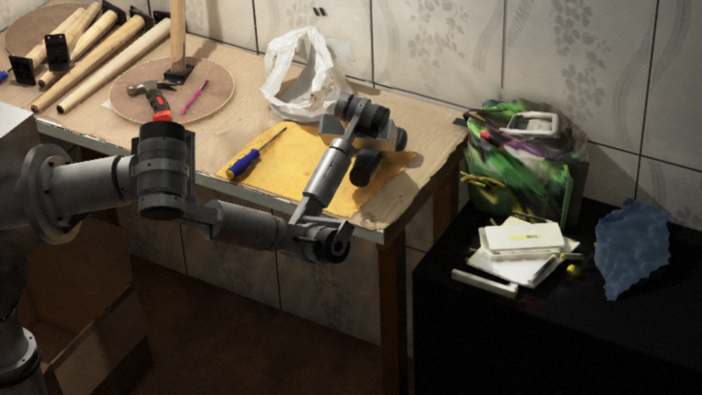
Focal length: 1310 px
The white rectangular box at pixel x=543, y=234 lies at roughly 2.71 m from the camera.
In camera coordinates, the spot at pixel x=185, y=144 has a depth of 2.11 m.
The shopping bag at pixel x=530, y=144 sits 2.74 m from the camera.
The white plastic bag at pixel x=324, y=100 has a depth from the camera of 2.91 m.
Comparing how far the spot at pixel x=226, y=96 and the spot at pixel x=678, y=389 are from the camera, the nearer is the spot at pixel x=678, y=389.
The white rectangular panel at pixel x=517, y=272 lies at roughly 2.65 m from the camera.
